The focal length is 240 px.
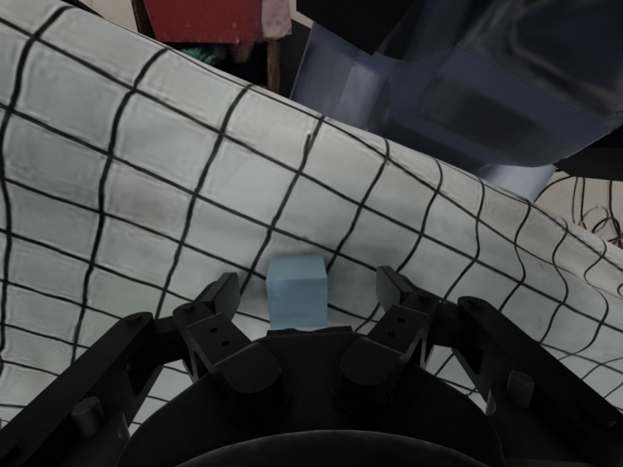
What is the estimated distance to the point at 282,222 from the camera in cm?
15.0

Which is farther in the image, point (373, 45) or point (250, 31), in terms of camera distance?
point (250, 31)

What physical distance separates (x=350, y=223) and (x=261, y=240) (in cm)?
6.0

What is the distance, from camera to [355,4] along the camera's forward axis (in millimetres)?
309

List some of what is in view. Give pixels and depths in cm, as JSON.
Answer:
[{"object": "light blue cube", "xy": [308, 275], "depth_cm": 13.6}]

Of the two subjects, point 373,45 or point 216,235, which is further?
point 373,45

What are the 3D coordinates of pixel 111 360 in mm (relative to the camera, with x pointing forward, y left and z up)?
(72, 60, -39)

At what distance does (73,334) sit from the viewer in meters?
0.180

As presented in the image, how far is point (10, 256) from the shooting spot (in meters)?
0.157

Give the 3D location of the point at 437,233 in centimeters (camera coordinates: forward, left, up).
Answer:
(16.7, -9.0, -0.1)

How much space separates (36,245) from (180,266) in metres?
0.088

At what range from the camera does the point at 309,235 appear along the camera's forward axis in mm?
156

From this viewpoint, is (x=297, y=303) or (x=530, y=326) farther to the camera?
(x=530, y=326)

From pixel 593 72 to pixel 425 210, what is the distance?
267mm

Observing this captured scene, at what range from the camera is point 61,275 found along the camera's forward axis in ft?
0.532

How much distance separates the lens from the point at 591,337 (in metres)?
0.195

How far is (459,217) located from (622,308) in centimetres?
18.2

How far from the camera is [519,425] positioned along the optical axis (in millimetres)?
55
